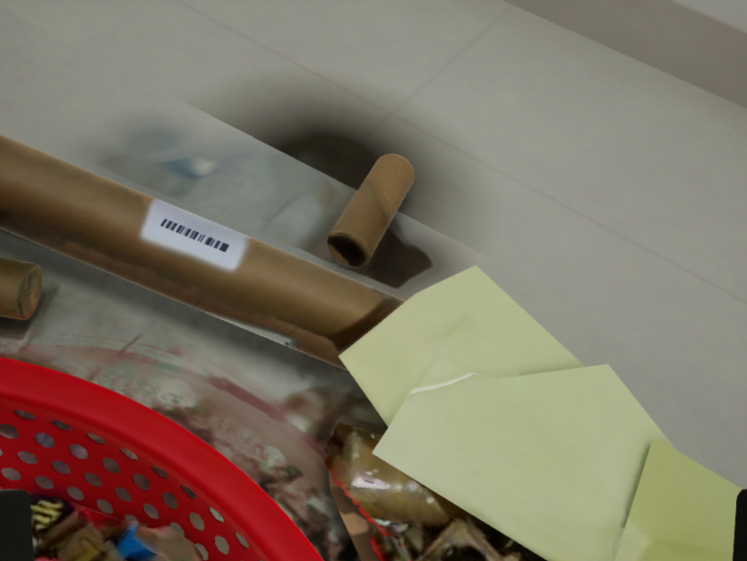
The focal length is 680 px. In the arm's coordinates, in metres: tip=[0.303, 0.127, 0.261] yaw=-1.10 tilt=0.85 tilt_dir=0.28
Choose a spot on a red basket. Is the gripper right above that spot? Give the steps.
Red basket: pixel (195, 470)
Where the gripper would land: below the picture
Error right in the picture ≈ -0.039 m
Error up in the picture ≈ 0.121 m
Picture right, in the arm's axes = (cos(yaw), sin(yaw)) = (cos(-1.10), sin(-1.10)) = (0.454, -0.891)
Picture up, in the arm's axes = (-sin(yaw), cos(yaw)) = (0.891, 0.454)
Move = error right · picture right + error up · picture up = -0.039 · (0.454, -0.891) + 0.121 · (0.891, 0.454) = (0.090, 0.090) m
Target = tip + move = (0.303, 0.127) + (0.090, 0.090) = (0.393, 0.217) m
Length of the move = √(0.090² + 0.090²) = 0.127 m
Lined up (within 0.02 m)? 0.127 ≥ 0.02, so no
